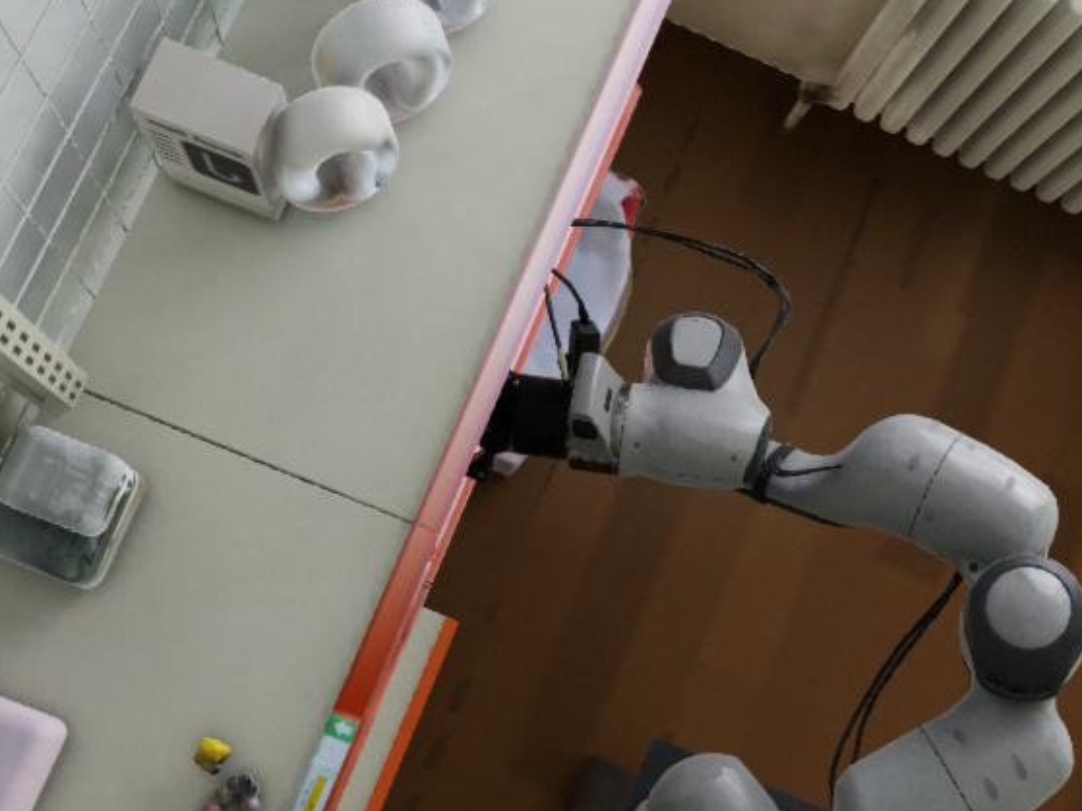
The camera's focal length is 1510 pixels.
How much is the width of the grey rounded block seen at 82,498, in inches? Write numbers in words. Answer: three inches
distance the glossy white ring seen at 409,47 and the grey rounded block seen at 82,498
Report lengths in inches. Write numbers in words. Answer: sixteen inches
